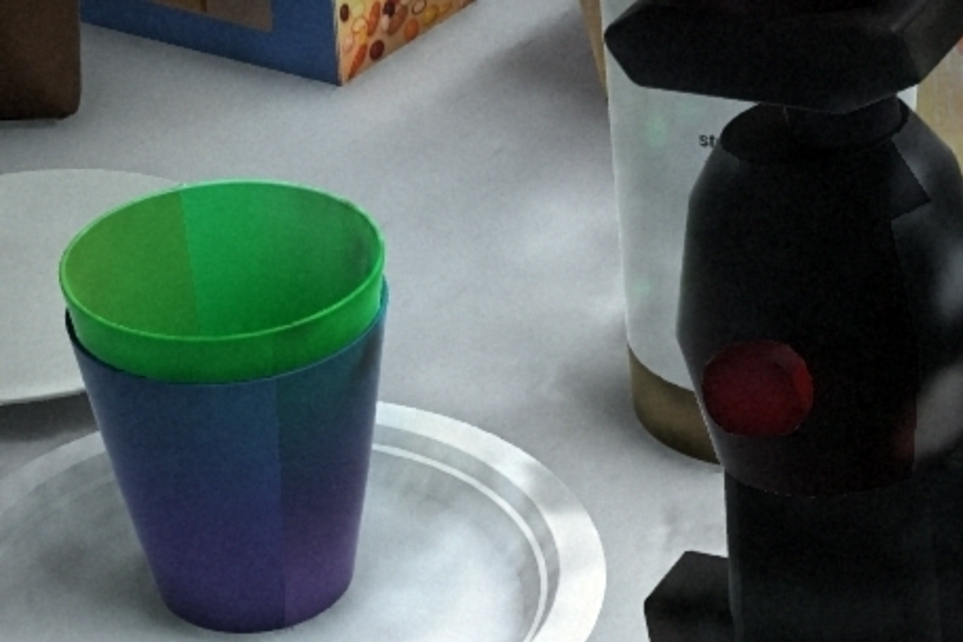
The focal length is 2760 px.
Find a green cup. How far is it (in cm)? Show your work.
Location: (322, 279)
Opposite edges: (59, 280), (382, 280)
Apparent span = 382 - 59 = 323 px
Real span ~ 7.9 cm
Distance = focal length * real span / apparent span = 2760 * 7.9 / 323 = 67.5 cm
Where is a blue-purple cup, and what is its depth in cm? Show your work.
Location: (229, 524)
Opposite edges: (114, 474), (371, 449)
Apparent span = sqrt((371 - 114)**2 + (474 - 449)**2) = 258 px
Real span ~ 6.3 cm
Distance = focal length * real span / apparent span = 2760 * 6.3 / 258 = 67.4 cm
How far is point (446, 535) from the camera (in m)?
0.73
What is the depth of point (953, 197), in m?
0.30
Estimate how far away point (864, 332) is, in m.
0.29
